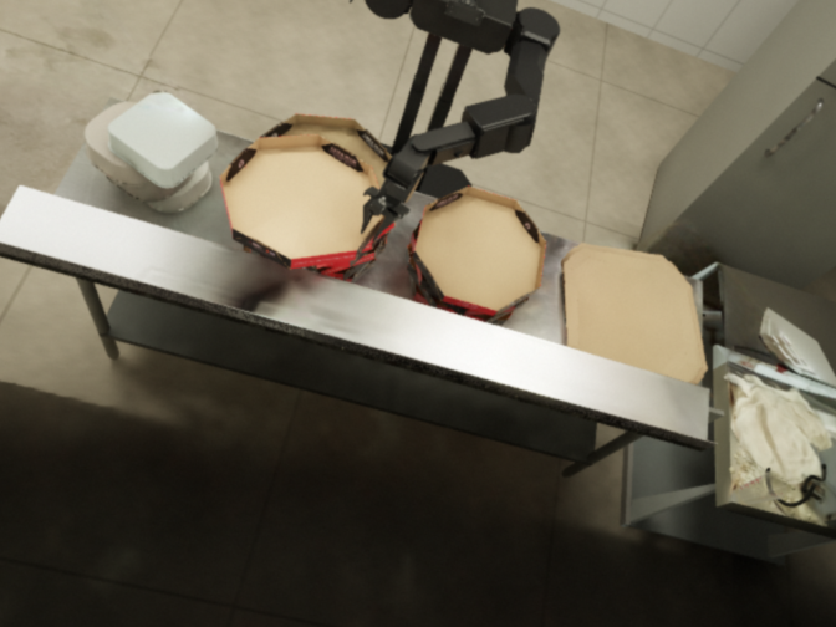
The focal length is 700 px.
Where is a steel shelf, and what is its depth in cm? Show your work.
Pixel: (556, 381)
Endpoints: (1, 218), (707, 414)
Span in pixels = √((707 - 1)² + (414 - 218)²) = 733 px
Physical span ≈ 179.6 cm
Depth = focal length · physical span / span in pixels = 700 · 179.6 / 733 = 171.5 cm
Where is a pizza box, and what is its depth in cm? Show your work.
Pixel: (458, 228)
Endpoints: (418, 233), (542, 268)
Span in pixels = √((542 - 418)² + (268 - 233)²) = 129 px
Physical span ≈ 36.3 cm
Depth = focal length · physical span / span in pixels = 700 · 36.3 / 129 = 197.0 cm
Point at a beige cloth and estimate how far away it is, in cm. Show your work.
Pixel: (769, 412)
Endpoints: (740, 377), (809, 476)
Span in pixels = √((809 - 740)² + (476 - 377)²) = 121 px
Physical span ≈ 39.4 cm
Depth = focal length · physical span / span in pixels = 700 · 39.4 / 121 = 227.9 cm
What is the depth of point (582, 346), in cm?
202.5
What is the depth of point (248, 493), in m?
2.469
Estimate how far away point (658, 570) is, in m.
2.785
